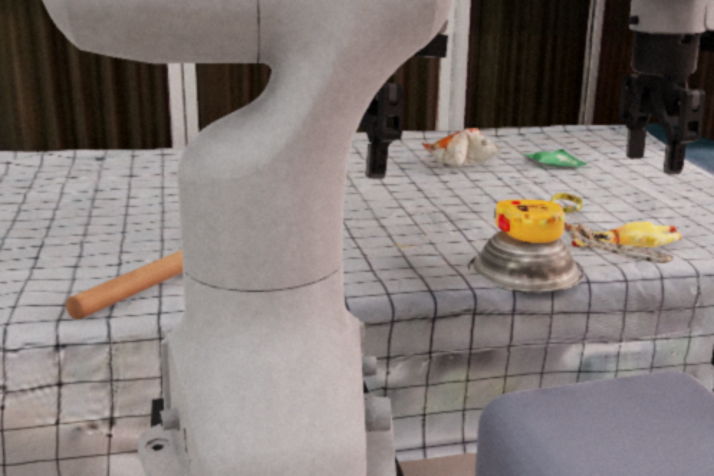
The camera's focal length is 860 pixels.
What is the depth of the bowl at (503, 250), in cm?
98.5
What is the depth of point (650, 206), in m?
1.250
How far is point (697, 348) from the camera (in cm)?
103.9
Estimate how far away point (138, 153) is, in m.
1.471
